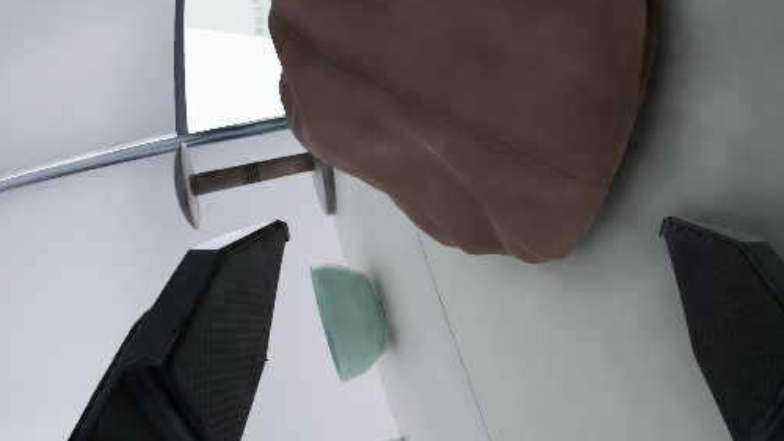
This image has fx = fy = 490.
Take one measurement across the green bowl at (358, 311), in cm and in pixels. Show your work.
Physical span ≈ 11.5 cm
Opposite edges: (337, 263), (368, 371)
Apparent span = √((368 − 337)² + (371 − 263)²) = 112 px
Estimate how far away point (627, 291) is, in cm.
13.1
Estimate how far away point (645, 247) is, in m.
0.122
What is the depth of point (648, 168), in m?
0.115
